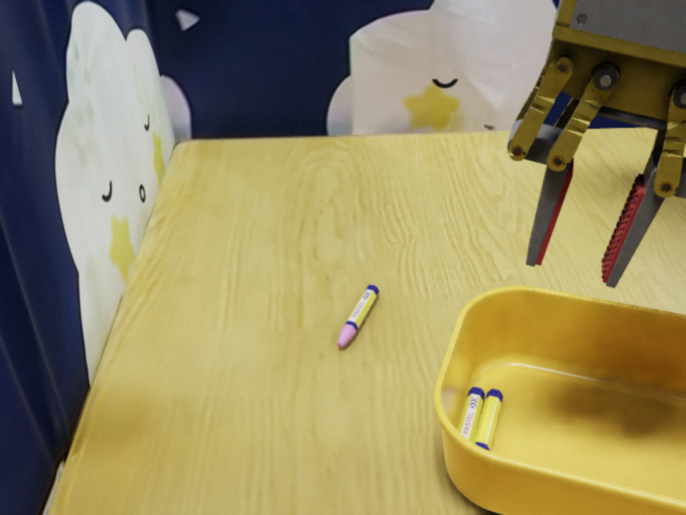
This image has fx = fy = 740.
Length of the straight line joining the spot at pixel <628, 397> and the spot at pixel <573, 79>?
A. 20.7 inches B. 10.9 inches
B. 10.9 inches
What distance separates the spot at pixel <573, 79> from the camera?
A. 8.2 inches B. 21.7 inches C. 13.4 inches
C. 13.4 inches
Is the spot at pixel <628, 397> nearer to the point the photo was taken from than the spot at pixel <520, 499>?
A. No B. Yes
A. No
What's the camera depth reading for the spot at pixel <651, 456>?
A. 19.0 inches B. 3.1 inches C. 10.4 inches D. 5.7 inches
A. 19.0 inches
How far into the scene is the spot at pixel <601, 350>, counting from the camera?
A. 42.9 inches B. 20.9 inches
B. 20.9 inches
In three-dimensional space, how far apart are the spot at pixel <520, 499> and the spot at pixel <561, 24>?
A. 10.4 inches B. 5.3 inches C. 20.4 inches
A. 10.4 inches
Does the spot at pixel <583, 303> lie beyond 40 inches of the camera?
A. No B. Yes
A. No
